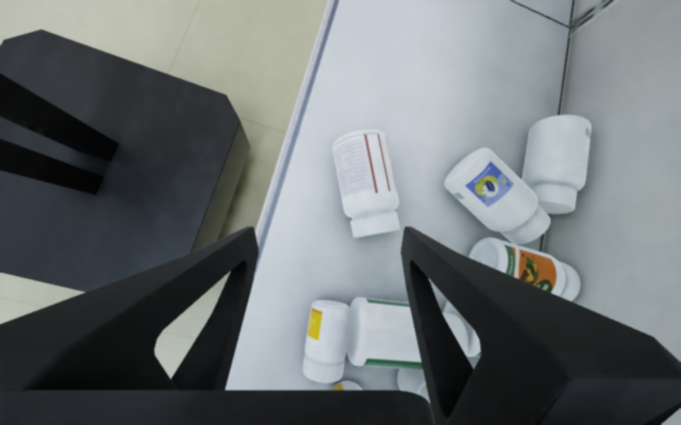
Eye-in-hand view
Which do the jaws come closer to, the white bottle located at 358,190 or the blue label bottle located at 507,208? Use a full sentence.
If you compare the white bottle located at 358,190 and the blue label bottle located at 507,208, the one nearest the gripper jaws is the white bottle.
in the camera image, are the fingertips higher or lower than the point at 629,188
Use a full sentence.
The fingertips are lower in the camera image.
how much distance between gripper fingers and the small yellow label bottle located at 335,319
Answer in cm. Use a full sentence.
The gap from the gripper tips to the small yellow label bottle located at 335,319 is around 11.1 cm.
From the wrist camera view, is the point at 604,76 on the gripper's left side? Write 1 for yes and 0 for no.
0
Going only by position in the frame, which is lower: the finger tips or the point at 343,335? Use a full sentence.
In the frame, the point at 343,335 appears lower than the finger tips.
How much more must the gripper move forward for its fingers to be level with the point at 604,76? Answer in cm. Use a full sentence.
The remaining forward travel before the fingers are even with the point at 604,76 is 21.1 cm.
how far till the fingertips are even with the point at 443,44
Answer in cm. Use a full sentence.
Looking down the gripper's axis, the fingertips are behind the point at 443,44 by 25.2 cm.
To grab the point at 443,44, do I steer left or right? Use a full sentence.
To grasp the point at 443,44, the jaws have to slide right.
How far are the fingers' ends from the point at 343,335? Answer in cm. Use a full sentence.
The separation between the fingertips and the point at 343,335 measures 12.2 cm.
